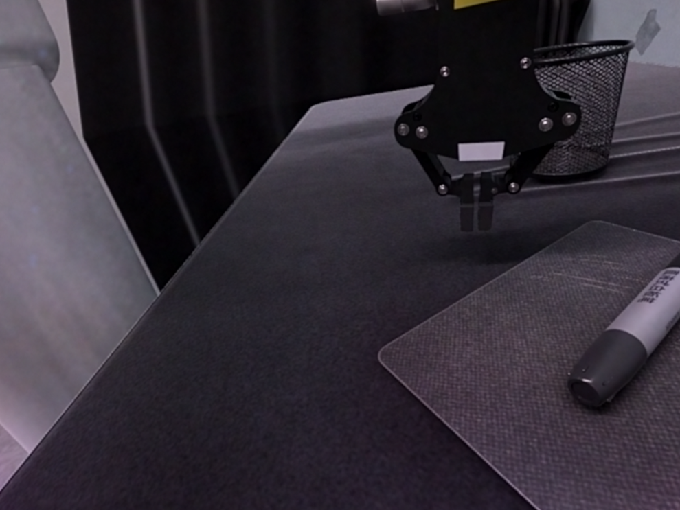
In terms of distance to the camera, which is greater: the black silver marker at [661, 316] or the black mesh pen holder at [558, 156]? Tell me briefly.

The black mesh pen holder is farther.

Range to the spot at pixel [209, 66]? Tell me briefly.

That's 1022 mm.

distance the spot at pixel [275, 110] and the black silver marker at [661, 316]
Tell me briefly.

That's roughly 1014 mm.

please estimate depth for the spot at pixel [275, 110]
Tell me briefly.

The spot at pixel [275, 110] sits about 1034 mm away.

At what distance from the camera does the spot at pixel [440, 158] appear? Tell me briefly.

I'd say 442 mm.

